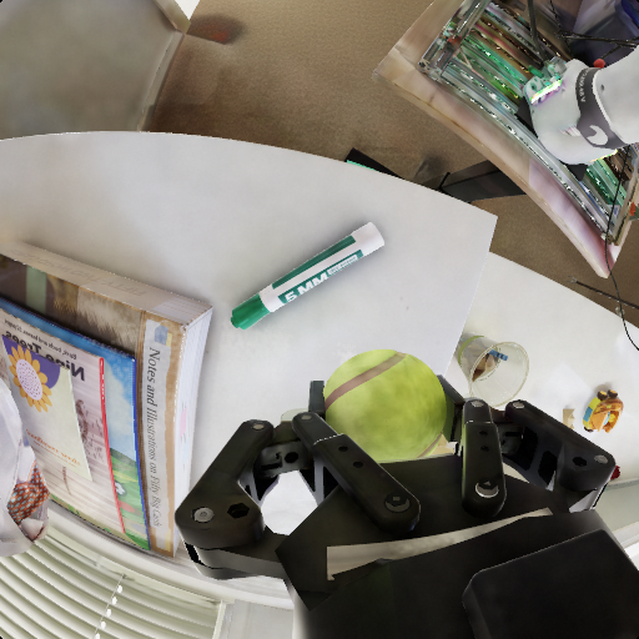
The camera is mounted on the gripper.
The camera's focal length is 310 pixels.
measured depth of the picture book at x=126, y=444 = 19.9 centimetres
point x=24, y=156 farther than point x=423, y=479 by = 10.6 centimetres
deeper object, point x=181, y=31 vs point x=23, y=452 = point x=181, y=31
